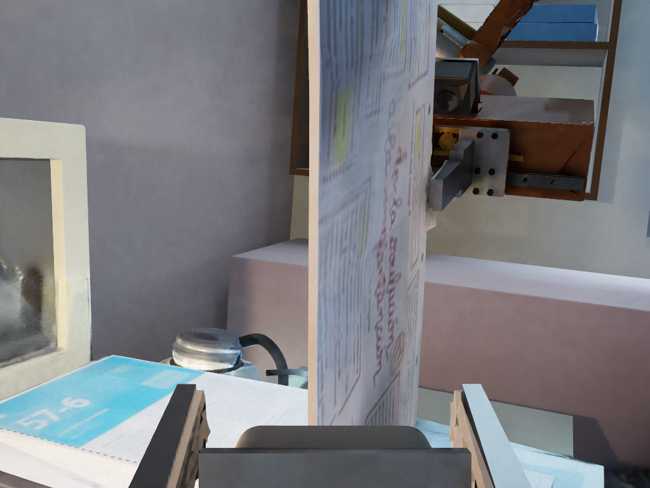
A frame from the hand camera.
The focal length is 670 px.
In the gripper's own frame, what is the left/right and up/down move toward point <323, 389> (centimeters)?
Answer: left by 0.2cm / down by 3.2cm
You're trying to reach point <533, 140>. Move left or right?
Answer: right
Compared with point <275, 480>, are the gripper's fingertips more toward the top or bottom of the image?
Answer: top
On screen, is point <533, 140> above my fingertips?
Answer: yes
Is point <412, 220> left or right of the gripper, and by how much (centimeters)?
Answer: right by 3.9cm
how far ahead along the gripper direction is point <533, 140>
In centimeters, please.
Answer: 23.8cm
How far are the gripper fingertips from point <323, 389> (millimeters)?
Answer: 65mm
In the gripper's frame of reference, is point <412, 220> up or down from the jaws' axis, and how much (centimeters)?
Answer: down by 1.0cm
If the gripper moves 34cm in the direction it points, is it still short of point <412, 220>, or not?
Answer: no
